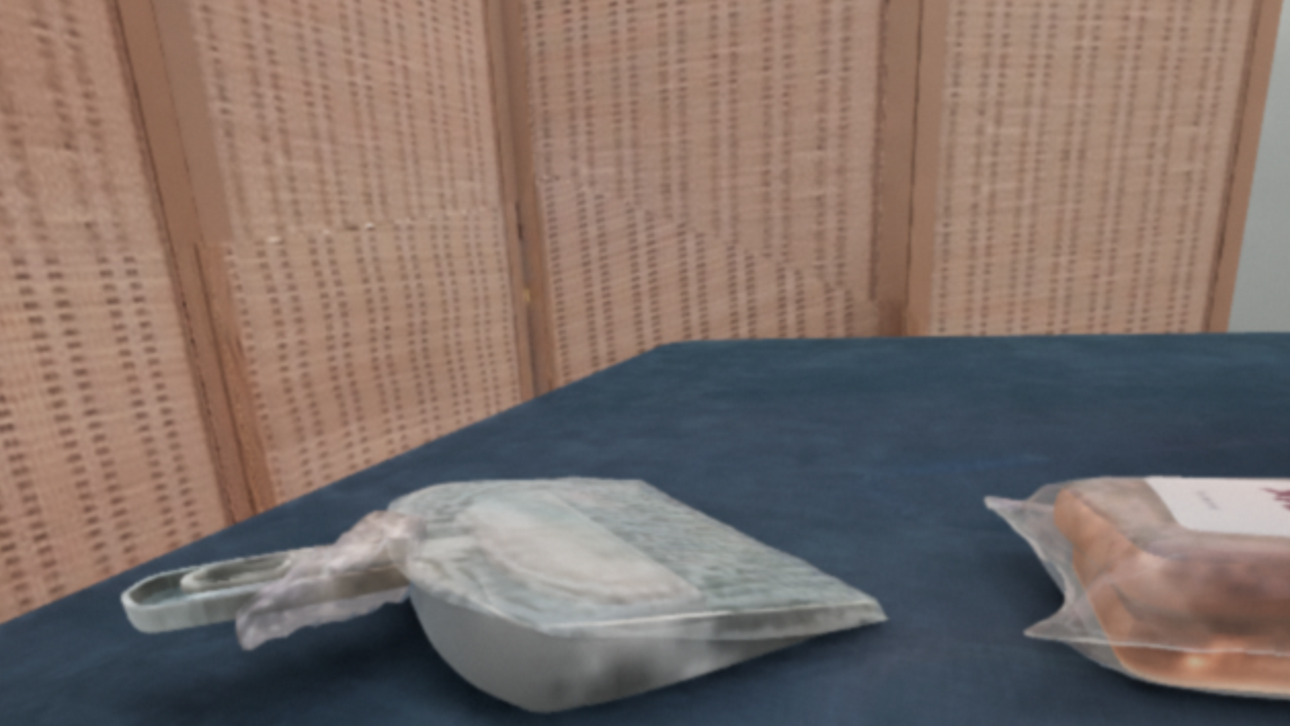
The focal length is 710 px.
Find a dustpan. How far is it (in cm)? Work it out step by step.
Pixel: (565, 579)
Opposite edges: (123, 606), (853, 587)
Span in the image = sqrt((853 - 123)^2 + (606 - 587)^2) = 730 px
True span ≈ 20.4 cm
Distance from the camera = focal length * true span / span in the image = 710 * 20.4 / 730 = 19.8 cm
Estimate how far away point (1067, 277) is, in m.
0.935
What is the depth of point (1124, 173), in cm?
91.3
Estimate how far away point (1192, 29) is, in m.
0.880
